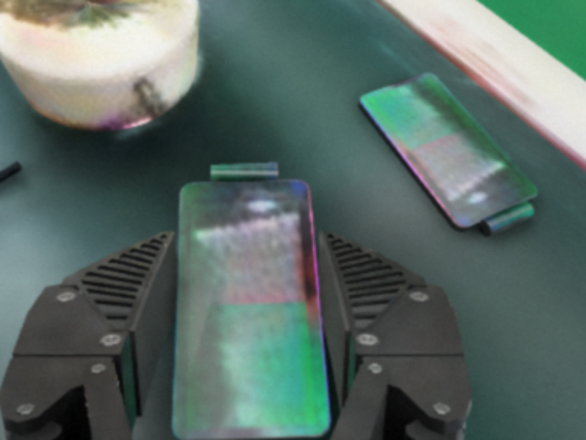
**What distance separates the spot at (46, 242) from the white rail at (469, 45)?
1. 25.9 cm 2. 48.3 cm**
1.

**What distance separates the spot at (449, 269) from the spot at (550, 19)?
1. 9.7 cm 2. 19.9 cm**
2.

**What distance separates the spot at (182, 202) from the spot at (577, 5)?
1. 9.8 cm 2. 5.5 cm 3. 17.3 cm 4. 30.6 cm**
4.

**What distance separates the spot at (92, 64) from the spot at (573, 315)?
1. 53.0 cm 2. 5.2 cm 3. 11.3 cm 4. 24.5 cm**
4.

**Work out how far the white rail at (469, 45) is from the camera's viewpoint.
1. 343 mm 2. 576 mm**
1.

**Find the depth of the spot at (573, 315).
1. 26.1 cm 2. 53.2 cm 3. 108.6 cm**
1.

